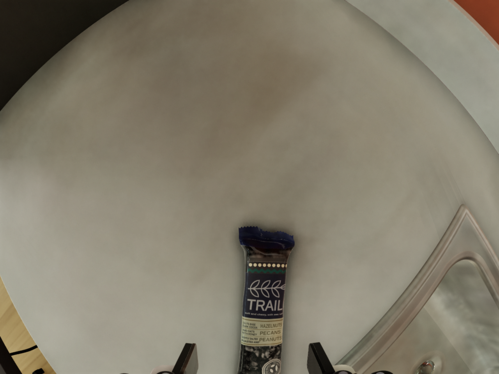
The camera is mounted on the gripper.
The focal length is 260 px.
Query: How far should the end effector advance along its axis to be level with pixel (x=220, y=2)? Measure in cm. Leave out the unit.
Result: 11.2
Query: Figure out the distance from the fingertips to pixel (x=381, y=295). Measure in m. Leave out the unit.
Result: 0.133
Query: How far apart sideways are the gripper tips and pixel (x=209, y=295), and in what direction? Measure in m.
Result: left by 0.036
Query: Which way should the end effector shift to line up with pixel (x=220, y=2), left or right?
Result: left
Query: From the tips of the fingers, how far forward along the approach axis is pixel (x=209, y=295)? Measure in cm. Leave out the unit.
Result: 5.4
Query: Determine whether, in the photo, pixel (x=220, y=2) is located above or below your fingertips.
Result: above
